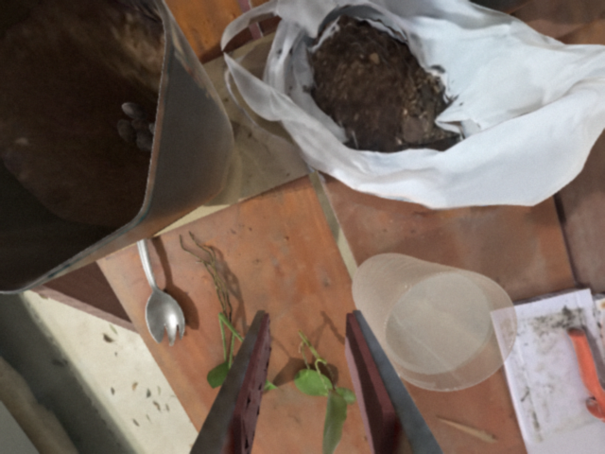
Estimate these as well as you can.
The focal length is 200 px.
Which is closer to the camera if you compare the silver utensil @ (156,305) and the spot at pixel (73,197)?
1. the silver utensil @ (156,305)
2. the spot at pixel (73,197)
2.

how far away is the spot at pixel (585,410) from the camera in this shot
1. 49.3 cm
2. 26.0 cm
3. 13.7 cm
2.

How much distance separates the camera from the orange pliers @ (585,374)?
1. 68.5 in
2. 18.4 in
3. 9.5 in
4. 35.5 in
3.

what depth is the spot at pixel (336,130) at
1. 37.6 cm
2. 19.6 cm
2.

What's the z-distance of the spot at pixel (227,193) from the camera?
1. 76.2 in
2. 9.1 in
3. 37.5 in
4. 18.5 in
2.

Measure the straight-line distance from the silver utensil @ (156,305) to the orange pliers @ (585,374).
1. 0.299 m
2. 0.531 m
2.

